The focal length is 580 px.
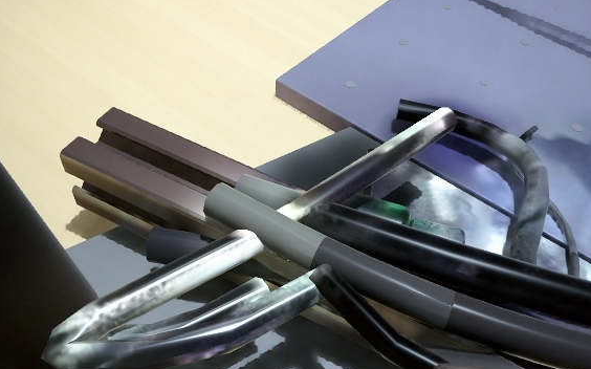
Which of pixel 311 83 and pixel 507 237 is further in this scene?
pixel 311 83

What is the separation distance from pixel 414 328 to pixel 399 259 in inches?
0.85

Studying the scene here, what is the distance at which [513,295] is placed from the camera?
0.174 m

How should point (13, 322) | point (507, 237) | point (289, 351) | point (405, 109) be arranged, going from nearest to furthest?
point (13, 322), point (289, 351), point (507, 237), point (405, 109)

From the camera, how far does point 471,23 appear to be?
0.335 m

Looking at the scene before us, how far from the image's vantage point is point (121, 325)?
16.2cm

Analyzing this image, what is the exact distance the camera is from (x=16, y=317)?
0.144 meters

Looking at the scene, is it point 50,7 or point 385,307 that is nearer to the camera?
point 385,307

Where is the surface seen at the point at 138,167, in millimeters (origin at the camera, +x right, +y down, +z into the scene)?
(-54, -6, 203)

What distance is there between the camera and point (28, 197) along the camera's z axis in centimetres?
24.2

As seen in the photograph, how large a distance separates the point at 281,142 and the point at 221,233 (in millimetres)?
94

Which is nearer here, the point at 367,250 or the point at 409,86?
the point at 367,250

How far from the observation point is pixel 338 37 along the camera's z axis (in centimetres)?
31.6

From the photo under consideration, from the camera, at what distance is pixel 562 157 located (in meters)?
0.265

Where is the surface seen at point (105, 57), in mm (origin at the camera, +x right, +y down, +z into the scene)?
(-99, -66, 306)

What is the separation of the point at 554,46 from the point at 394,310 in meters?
0.229

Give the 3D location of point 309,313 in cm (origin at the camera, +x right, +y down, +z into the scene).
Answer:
(0.5, 4.5, 19.8)

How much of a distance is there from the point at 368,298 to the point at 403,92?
0.482ft

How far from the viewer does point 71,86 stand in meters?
0.289

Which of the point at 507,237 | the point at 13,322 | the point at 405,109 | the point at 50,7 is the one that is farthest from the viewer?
the point at 50,7

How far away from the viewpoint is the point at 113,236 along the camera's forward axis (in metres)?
0.224

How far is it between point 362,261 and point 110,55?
0.202 m

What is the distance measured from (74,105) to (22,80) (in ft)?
0.107
